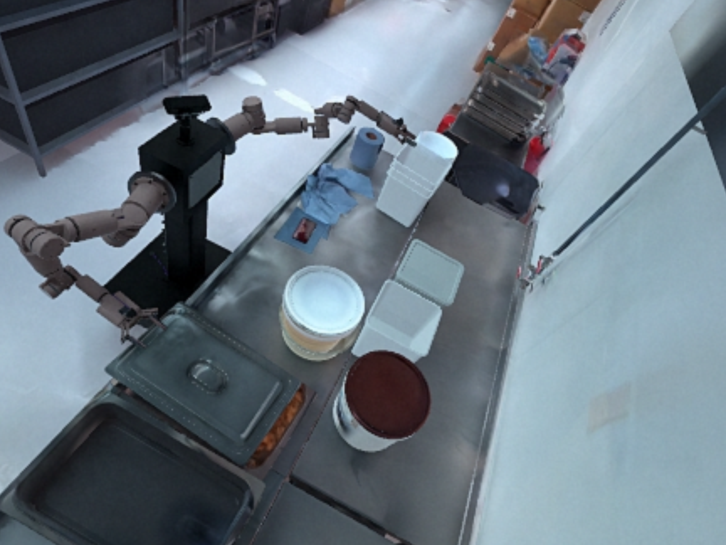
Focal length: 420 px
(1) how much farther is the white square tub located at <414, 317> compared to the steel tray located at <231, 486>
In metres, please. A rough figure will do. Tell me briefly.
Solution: Around 0.5 m deeper.
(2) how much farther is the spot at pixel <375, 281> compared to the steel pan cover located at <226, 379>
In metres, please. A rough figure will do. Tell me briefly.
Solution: Around 0.5 m deeper.
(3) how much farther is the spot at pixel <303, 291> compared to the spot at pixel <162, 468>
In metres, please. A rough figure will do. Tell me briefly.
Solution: Around 0.3 m deeper.
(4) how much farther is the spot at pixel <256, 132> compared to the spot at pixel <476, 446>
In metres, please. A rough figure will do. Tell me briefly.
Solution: Around 0.4 m deeper.
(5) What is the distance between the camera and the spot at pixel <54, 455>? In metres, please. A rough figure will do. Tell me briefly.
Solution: The depth is 1.1 m.
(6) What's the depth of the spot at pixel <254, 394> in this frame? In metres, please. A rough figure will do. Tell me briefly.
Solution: That's 1.3 m.
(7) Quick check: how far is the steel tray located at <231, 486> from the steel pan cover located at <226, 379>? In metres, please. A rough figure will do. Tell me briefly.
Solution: Somewhere around 0.3 m.
